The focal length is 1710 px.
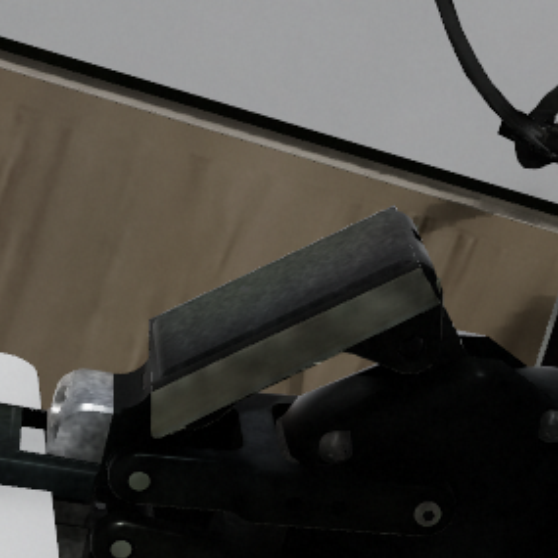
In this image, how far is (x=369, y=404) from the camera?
1.111 feet

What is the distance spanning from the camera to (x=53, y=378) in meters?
0.641

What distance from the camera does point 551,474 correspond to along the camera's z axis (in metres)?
0.342

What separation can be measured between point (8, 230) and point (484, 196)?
173mm

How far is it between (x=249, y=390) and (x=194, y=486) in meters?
0.024

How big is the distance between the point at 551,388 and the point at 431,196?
0.880ft

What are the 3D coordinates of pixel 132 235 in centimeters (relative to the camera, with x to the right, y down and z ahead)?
(-5.3, -1.5, 61.3)

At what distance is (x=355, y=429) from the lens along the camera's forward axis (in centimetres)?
33.7

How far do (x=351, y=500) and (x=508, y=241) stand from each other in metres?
0.296

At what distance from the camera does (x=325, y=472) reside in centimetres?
33.5

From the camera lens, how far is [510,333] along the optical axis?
2.087 ft

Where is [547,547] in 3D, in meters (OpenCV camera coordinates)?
(0.053, 0.053, 0.341)

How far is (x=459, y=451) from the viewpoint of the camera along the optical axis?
34.0 cm

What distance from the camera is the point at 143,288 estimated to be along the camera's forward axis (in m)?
0.623

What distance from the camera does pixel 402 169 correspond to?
0.618 metres

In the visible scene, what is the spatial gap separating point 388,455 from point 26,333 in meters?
0.314

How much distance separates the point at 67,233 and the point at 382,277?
30.8 centimetres

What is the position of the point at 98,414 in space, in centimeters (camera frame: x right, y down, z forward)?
(-3.5, 2.6, 33.2)
